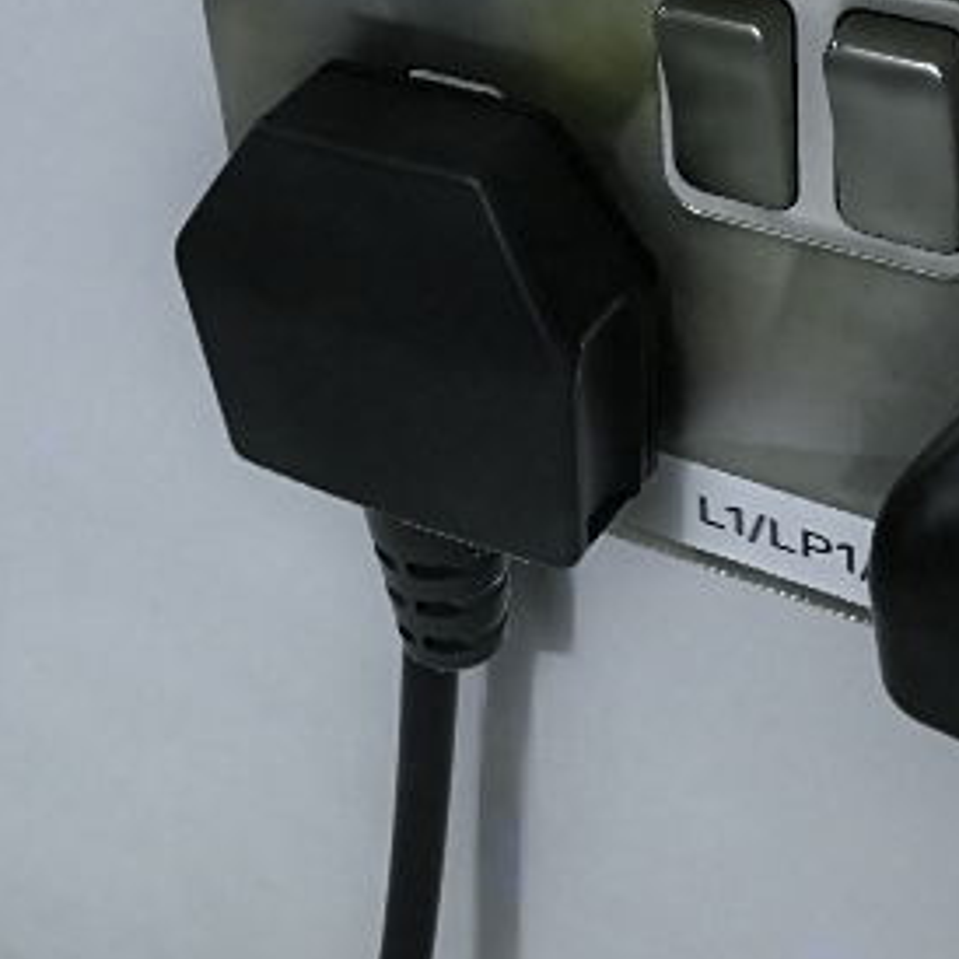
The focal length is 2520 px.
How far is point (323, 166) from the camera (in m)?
0.254
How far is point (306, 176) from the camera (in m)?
0.256
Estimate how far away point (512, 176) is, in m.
0.245
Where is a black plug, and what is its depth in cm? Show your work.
Position in the image: (355, 222)
Edge pixels: (255, 122), (605, 528)
Apparent size = √((605 - 255)² + (528 - 122)²) = 536 px
Real size ≈ 5.6 cm
Distance from the camera = focal length · real size / apparent size = 2520 · 5.6 / 536 = 26.3 cm
